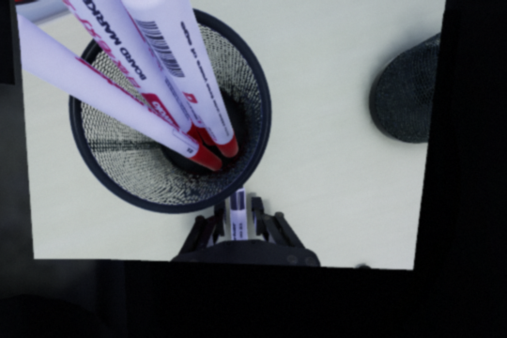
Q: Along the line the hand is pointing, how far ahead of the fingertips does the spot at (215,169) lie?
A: approx. 1.2 centimetres
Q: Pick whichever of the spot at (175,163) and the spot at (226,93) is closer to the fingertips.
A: the spot at (175,163)
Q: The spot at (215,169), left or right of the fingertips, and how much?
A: 2.1 centimetres to the left
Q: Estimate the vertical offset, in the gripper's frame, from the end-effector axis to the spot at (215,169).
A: 2.9 centimetres up
